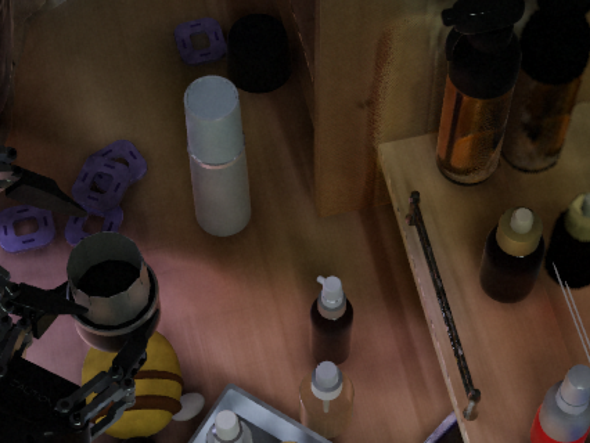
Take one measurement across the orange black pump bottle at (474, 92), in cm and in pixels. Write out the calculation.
Real size ≈ 4.9 cm
Opposite edges: (444, 91), (512, 94)
Apparent size = √((512 - 444)² + (94 - 91)²) = 68 px
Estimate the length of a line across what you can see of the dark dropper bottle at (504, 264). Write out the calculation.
Real size ≈ 4.2 cm
Opposite edges: (482, 258), (538, 274)
Apparent size = √((538 - 482)² + (274 - 258)²) = 58 px
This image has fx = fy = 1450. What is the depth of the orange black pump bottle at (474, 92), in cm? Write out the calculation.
Depth = focal length × real size / apparent size = 1450 × 4.9 / 68 = 104.5 cm
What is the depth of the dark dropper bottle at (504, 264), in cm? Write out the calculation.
Depth = focal length × real size / apparent size = 1450 × 4.2 / 58 = 105.0 cm
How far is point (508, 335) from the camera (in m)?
1.072
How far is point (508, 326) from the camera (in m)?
1.076
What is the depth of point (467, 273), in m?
1.097
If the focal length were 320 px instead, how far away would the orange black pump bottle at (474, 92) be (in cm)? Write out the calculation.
Depth = focal length × real size / apparent size = 320 × 4.9 / 68 = 23.1 cm
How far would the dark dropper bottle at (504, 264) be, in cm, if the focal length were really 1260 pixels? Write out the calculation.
Depth = focal length × real size / apparent size = 1260 × 4.2 / 58 = 91.2 cm
